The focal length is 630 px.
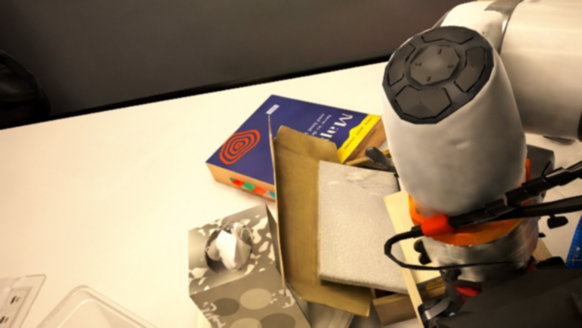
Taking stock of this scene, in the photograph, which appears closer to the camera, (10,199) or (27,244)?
(27,244)

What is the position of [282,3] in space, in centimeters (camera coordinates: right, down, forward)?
(-3.3, -60.1, 237.0)

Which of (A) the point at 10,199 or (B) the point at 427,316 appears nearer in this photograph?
(B) the point at 427,316

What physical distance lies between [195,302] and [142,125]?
651 mm

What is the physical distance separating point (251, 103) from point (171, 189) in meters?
0.238

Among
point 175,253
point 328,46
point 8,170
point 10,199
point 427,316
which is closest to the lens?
point 427,316

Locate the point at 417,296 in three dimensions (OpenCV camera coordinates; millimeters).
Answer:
(124, 130, 620)

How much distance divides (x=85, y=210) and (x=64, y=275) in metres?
0.152

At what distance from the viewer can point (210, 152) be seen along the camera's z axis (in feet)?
3.812

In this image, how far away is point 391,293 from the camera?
803 millimetres

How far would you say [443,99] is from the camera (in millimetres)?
368

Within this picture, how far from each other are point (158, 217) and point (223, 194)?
12.1 cm

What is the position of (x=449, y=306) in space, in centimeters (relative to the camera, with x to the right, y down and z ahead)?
(13.7, 12.3, 54.6)

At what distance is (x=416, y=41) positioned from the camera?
40.1 centimetres

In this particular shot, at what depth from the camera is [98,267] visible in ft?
3.409

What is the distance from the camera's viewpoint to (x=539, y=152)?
0.504 meters

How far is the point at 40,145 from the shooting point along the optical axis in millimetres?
1405

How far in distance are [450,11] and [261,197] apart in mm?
599

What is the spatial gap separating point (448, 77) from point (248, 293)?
0.451 meters

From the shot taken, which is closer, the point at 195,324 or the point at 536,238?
the point at 536,238

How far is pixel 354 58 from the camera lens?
2483 mm

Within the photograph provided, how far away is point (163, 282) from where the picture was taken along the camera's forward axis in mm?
962

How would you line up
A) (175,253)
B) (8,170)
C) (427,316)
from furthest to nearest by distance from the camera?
(8,170) > (175,253) > (427,316)
